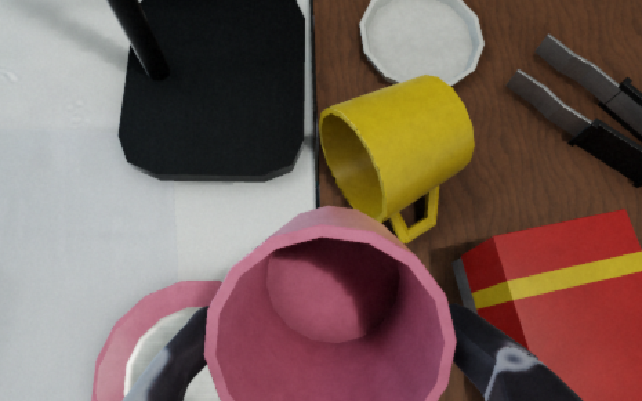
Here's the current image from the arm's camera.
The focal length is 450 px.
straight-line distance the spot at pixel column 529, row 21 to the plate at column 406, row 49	8.8 centimetres
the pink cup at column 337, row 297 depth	16.2 centimetres
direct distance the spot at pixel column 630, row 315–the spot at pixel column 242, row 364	15.8 centimetres
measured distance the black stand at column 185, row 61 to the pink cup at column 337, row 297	17.4 centimetres
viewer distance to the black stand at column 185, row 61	26.4 centimetres
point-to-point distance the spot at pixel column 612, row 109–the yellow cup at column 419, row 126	15.2 centimetres
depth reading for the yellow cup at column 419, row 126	20.3 centimetres
